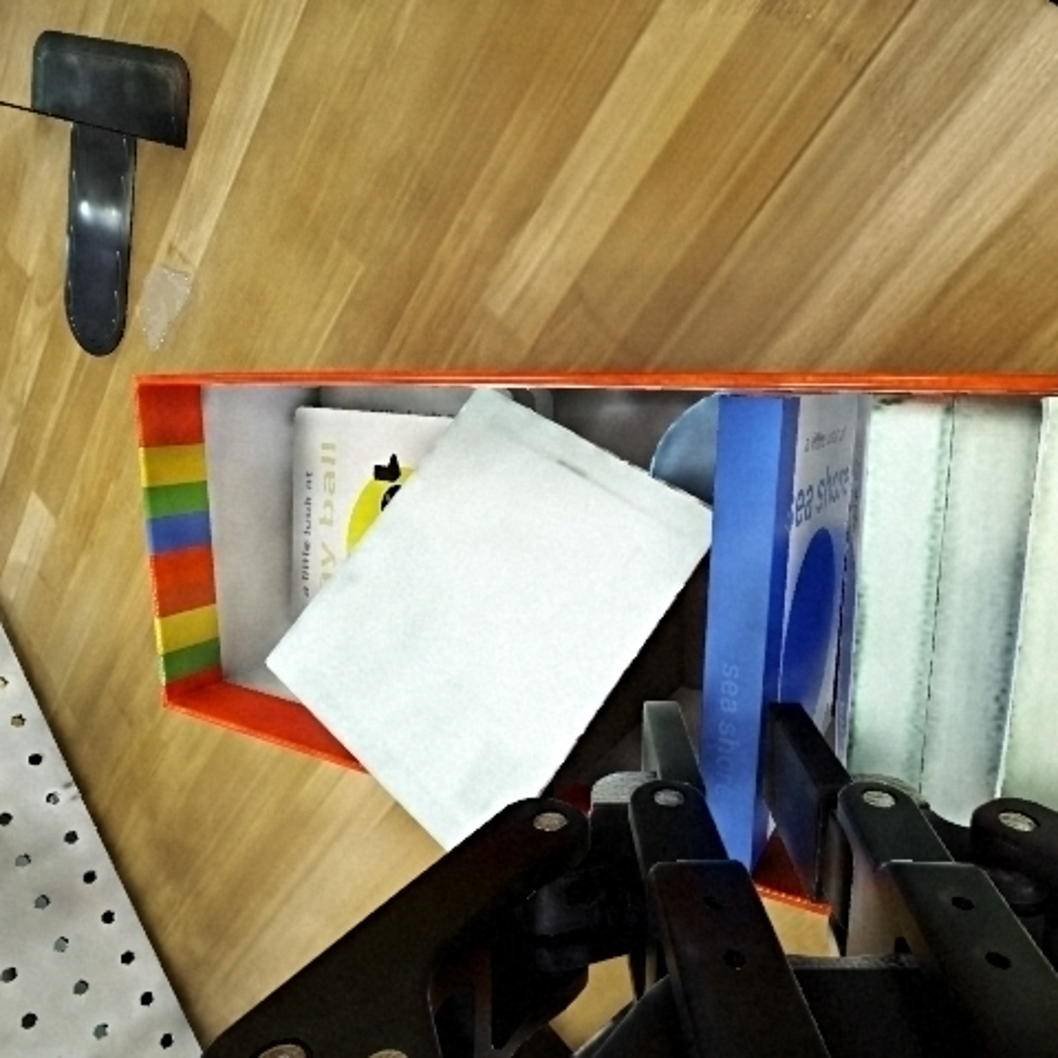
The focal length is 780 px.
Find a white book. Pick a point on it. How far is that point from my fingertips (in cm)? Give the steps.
Where the fingertips would meet: pixel (720, 744), depth ≈ 16.6 cm
White book: pixel (448, 666), depth ≈ 19.7 cm
Forward = object depth - fingertip depth = 19.7 - 16.6 = 3.1 cm
Right of the fingertips ≈ -6.4 cm
Down from the fingertips ≈ -1.1 cm
Straight-line distance = √(forward² + right² + down²) = √(3.1² + (-6.4)² + (-1.1)²) = 7.2 cm
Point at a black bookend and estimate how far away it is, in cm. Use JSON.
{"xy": [120, 89], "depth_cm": 35.5}
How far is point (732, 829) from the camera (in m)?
0.17
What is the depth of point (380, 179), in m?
0.30
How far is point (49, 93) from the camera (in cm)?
37.9
